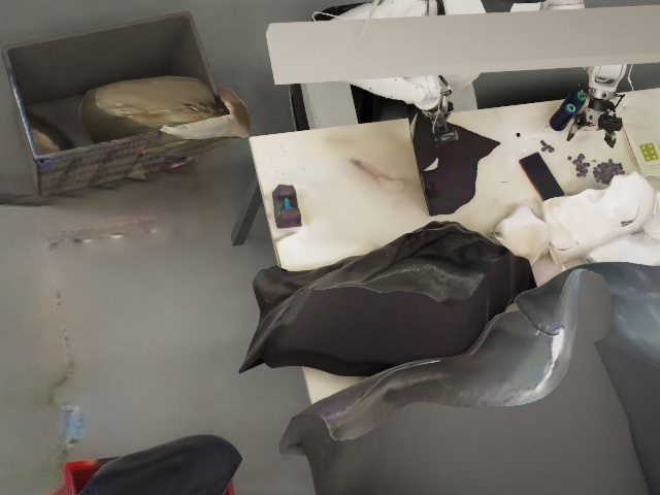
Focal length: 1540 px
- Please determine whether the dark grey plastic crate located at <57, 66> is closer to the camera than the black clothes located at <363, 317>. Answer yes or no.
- No.
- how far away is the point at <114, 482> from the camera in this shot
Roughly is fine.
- 4.5 m.
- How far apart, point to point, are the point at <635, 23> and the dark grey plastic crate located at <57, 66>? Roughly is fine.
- 2.4 m.
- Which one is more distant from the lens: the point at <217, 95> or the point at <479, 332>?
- The point at <217, 95>.
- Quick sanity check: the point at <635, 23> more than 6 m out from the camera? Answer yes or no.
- No.
